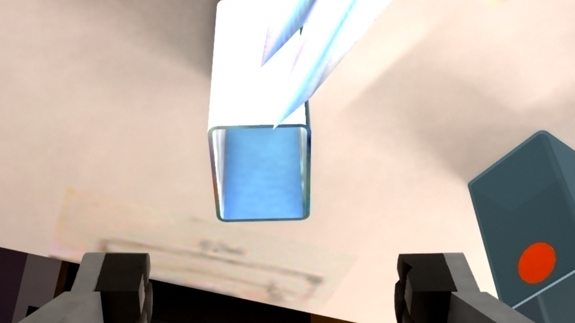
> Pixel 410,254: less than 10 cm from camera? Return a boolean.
false
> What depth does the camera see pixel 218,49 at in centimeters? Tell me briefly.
I'd estimate 24.8 cm.
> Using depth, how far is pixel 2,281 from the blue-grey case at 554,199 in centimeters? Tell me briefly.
My estimate is 133.1 cm.
